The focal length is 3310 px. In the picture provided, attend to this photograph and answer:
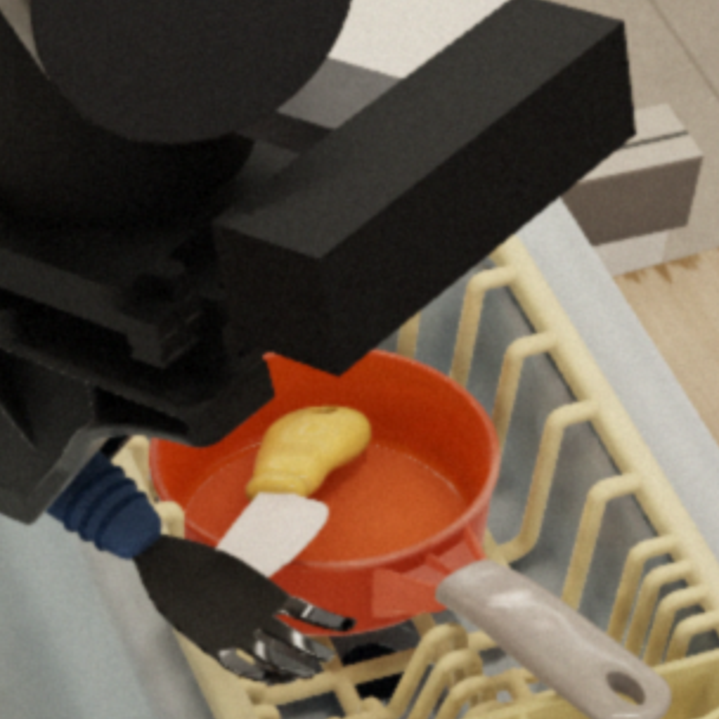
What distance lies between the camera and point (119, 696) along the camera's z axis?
79.5cm

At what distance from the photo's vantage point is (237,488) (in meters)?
0.875

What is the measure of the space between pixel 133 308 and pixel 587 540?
0.235 metres

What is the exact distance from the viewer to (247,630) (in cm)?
72.7

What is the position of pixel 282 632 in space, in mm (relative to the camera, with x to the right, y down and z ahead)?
(-17, 60, 727)

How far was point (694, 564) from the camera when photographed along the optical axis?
2.651 feet

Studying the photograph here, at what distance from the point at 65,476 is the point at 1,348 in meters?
0.033

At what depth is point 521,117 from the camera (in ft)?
1.975

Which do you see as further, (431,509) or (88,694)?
(431,509)

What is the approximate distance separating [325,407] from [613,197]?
16.4 cm

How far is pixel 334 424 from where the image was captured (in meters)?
0.869

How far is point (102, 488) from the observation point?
735mm

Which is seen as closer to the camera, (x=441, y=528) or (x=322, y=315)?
(x=322, y=315)

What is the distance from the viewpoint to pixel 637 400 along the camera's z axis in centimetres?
85.4

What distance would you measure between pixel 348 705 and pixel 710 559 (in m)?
0.099

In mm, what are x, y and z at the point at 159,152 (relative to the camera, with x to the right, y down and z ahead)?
(-38, -40, 637)

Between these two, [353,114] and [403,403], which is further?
[403,403]
